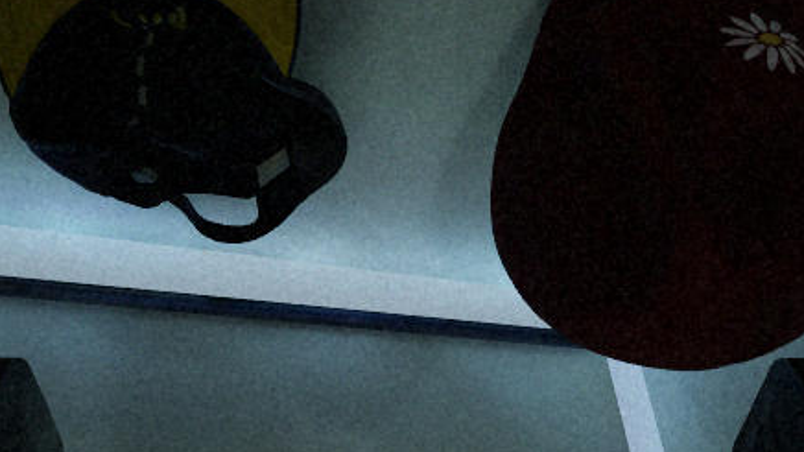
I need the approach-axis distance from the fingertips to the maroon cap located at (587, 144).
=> 9.5 inches
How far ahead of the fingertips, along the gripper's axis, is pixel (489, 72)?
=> 15.1 inches
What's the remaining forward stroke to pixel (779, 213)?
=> 7.7 inches
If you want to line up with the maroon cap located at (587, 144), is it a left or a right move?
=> right
